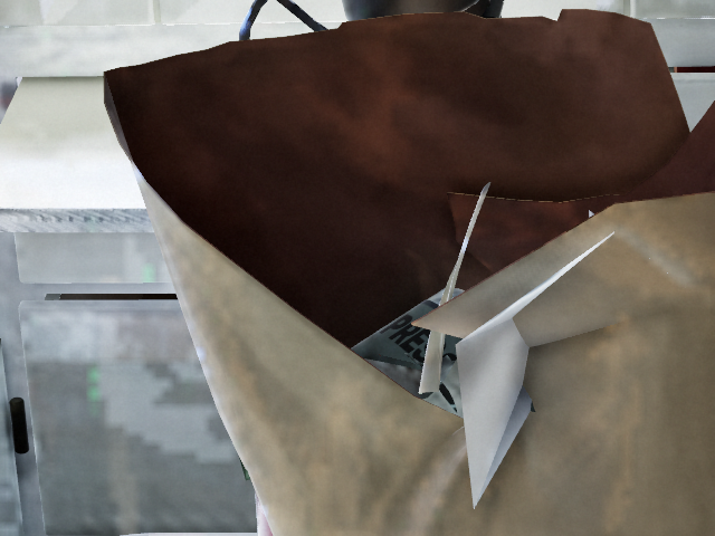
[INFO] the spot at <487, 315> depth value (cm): 104.3
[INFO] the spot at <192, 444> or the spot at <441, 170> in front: spot at <441, 170>
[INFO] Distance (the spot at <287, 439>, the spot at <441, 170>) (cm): 13.4
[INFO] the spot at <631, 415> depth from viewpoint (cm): 106.6
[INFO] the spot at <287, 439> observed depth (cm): 120.7
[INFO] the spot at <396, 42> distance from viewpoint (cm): 116.2
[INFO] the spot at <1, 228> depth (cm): 172.3
